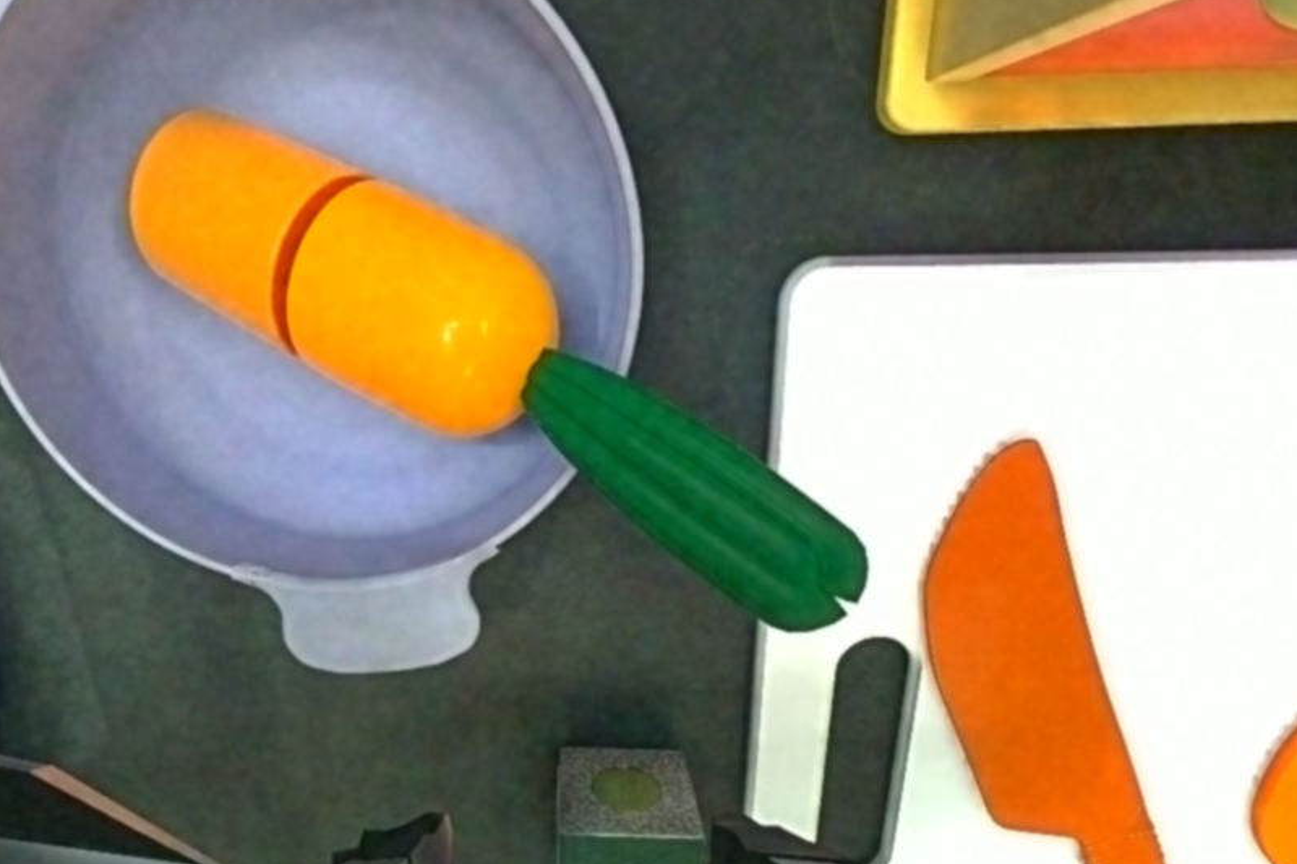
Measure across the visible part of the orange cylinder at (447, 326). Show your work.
Physical size ≈ 14.2 cm
Edge pixels: (141, 154), (868, 563)
Apparent size = √((868 − 141)² + (563 − 154)²) = 834 px
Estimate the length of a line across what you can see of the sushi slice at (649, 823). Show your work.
Physical size ≈ 3.6 cm
Edge pixels: (557, 821), (701, 825)
Apparent size = √((701 − 557)² + (825 − 821)²) = 144 px
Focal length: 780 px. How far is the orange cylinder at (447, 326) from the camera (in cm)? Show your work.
Distance from the camera = focal length × physical size / apparent size = 780 × 14.2 / 834 = 13.3 cm
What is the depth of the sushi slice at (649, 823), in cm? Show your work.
Distance from the camera = focal length × physical size / apparent size = 780 × 3.6 / 144 = 19.5 cm
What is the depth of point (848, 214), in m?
0.177
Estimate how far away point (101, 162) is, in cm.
15.8
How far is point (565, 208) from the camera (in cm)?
16.5
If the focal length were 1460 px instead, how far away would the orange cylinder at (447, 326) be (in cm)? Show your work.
Distance from the camera = focal length × physical size / apparent size = 1460 × 14.2 / 834 = 24.9 cm
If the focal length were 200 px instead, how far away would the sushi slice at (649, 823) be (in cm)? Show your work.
Distance from the camera = focal length × physical size / apparent size = 200 × 3.6 / 144 = 5.0 cm
